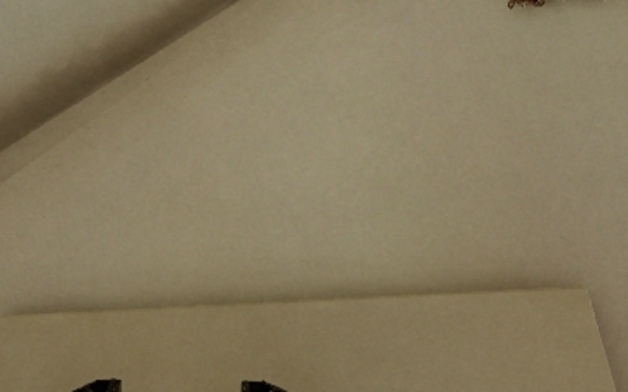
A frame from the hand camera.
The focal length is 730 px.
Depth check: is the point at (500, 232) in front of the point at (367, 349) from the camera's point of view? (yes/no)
No.
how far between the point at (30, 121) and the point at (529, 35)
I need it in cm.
Best guess: 23.1cm.
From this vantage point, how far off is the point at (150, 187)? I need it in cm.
Close to 30.2cm.
